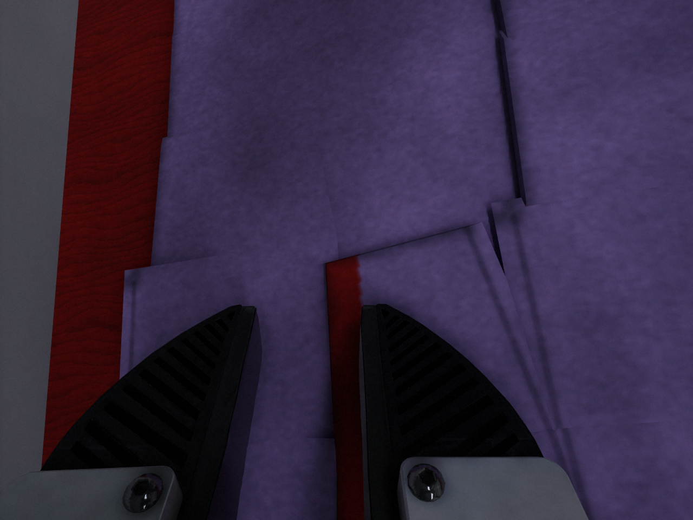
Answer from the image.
Of point x=99, y=209 and point x=534, y=363, the camera is farther from point x=99, y=209.
The 3D distance between point x=99, y=209 and point x=355, y=160 comes to 6 inches.
Of point x=355, y=160 and point x=533, y=390, the camera is farther from point x=355, y=160.
Relative to the camera, point x=204, y=246 sits at a depth of 7 inches.
Ranking point x=296, y=0 and point x=359, y=489 by depth, the farther comes out as point x=296, y=0.
A straight line from point x=204, y=246 to point x=359, y=489 would be 4 inches long.
